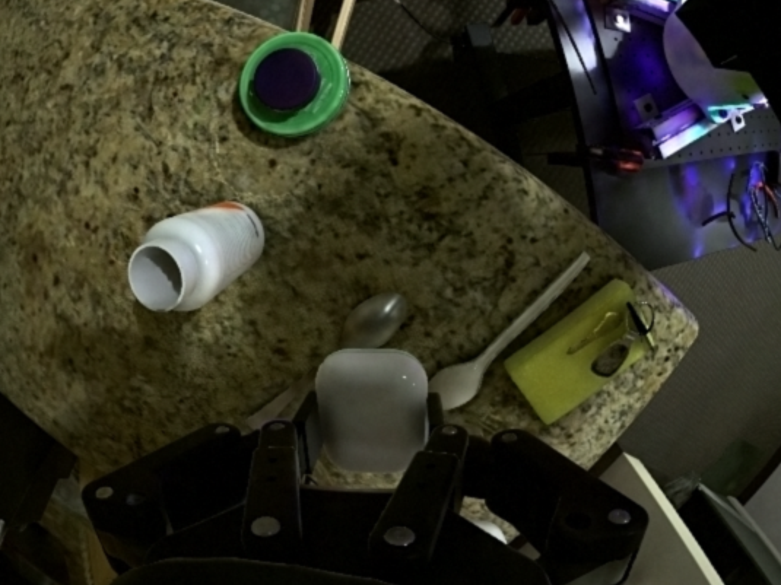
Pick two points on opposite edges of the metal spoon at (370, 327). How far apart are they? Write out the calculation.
Actual size ≈ 3.3 cm
Edges: (353, 310), (385, 342)
Apparent size = sqrt((385 - 353)^2 + (342 - 310)^2) = 45 px
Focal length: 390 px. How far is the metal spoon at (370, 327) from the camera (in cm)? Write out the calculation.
Distance = focal length * actual size / apparent size = 390 * 3.3 / 45 = 28.6 cm
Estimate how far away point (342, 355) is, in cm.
14.6
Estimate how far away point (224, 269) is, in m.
0.187
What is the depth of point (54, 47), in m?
0.187
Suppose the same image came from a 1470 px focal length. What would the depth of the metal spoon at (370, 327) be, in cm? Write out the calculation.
Distance = focal length * actual size / apparent size = 1470 * 3.3 / 45 = 107.8 cm
